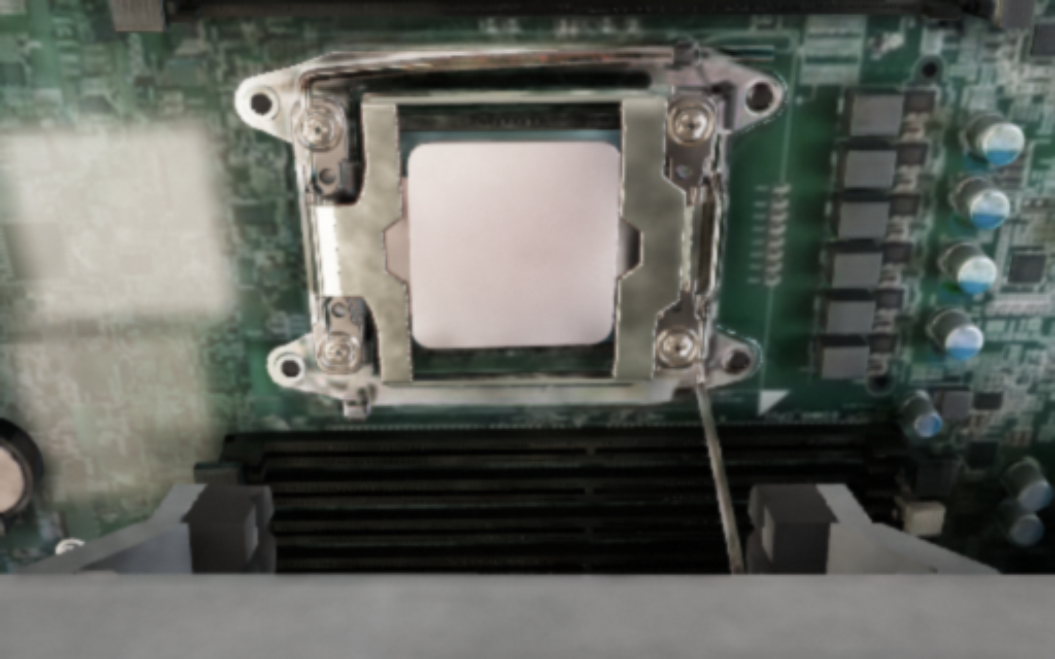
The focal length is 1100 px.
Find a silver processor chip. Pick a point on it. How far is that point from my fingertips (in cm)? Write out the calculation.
Where the fingertips would meet: pixel (511, 522), depth ≈ 18.2 cm
Silver processor chip: pixel (534, 231), depth ≈ 21.4 cm
Ahead = object depth - fingertip depth = 21.4 - 18.2 = 3.2 cm
Right of the fingertips ≈ 0.4 cm
Down from the fingertips ≈ -5.1 cm
Total distance = √(ahead² + right² + down²) = √(3.2² + 0.4² + (-5.1)²) = 6.0 cm
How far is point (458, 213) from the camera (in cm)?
21.2
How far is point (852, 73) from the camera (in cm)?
20.8
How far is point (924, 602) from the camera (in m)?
0.120
